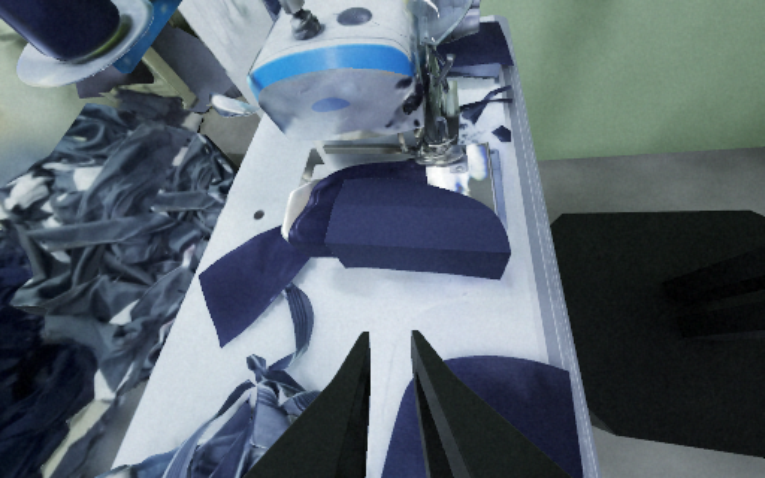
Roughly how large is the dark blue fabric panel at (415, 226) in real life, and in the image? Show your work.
Real size ≈ 15.9 cm
Edges: (330, 220), (506, 234)
Size in the image = √((506 - 330)² + (234 - 220)²) = 177 px
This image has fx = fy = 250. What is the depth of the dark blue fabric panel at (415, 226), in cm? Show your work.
Distance from the camera = focal length × real size / size in the image = 250 × 15.9 / 177 = 22.5 cm
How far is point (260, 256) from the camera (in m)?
0.384
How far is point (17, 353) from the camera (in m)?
1.113
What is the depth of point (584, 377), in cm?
64.0
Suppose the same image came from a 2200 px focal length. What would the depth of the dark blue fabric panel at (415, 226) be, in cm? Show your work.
Distance from the camera = focal length × real size / size in the image = 2200 × 15.9 / 177 = 197.6 cm
